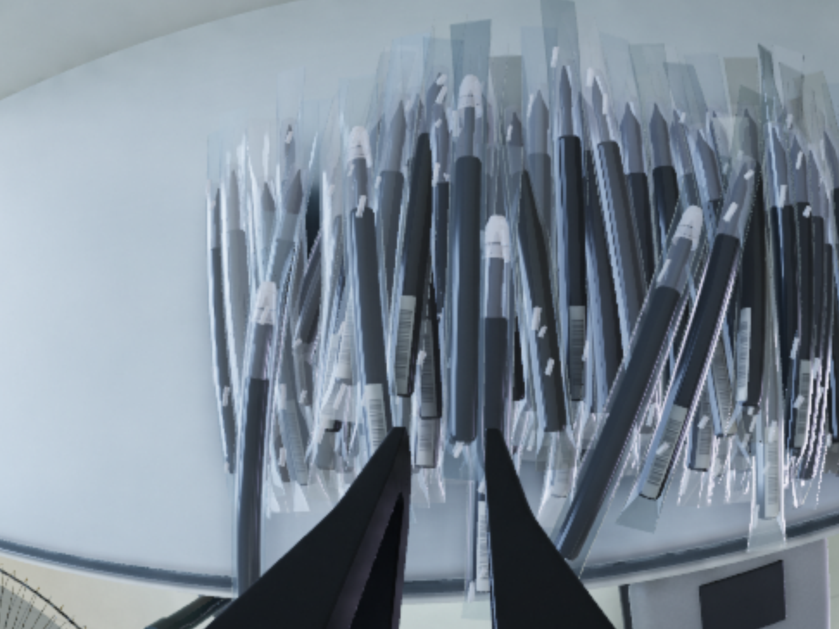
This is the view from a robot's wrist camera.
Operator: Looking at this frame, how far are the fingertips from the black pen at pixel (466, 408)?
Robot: 31 mm
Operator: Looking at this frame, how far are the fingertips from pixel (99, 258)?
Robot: 202 mm
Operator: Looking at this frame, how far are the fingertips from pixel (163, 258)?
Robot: 167 mm
